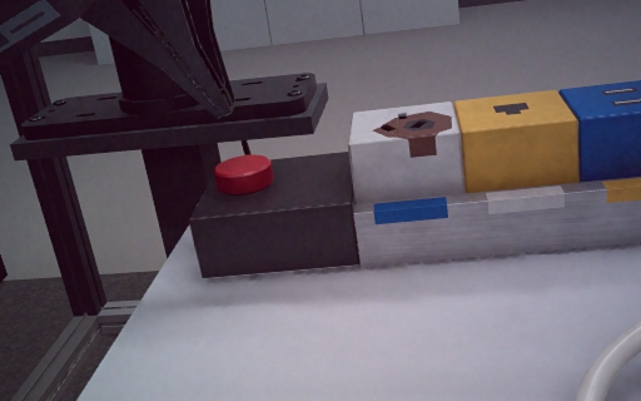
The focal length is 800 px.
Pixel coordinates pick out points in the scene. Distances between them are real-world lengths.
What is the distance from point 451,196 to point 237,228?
0.090 metres

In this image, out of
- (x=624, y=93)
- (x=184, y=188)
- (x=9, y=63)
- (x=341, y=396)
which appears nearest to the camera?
(x=341, y=396)

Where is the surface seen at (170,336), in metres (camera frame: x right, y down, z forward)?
(-0.058, 0.053, 0.309)

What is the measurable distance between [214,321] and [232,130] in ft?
0.734

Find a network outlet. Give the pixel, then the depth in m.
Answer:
(498, 154), 0.323 m

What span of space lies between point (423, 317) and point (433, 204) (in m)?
0.051

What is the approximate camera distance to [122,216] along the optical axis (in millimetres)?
2083

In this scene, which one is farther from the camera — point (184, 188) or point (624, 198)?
point (184, 188)

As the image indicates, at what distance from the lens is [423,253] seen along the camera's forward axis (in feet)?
1.091

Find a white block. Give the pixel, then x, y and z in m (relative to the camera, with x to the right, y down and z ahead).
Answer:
(393,140), at (0.030, -0.024, 0.325)

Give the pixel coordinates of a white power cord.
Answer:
[599, 380]

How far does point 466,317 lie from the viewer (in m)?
0.293

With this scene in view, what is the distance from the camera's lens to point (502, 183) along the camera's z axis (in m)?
0.328

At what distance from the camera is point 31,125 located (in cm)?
54.1

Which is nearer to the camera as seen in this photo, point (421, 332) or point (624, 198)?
point (421, 332)

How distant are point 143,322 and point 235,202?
0.209ft

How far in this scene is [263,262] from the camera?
0.340 metres

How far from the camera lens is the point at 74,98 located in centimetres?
59.9

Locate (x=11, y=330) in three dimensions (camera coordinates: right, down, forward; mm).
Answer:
(-616, 259, 1590)

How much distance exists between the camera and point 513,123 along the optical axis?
0.320 m
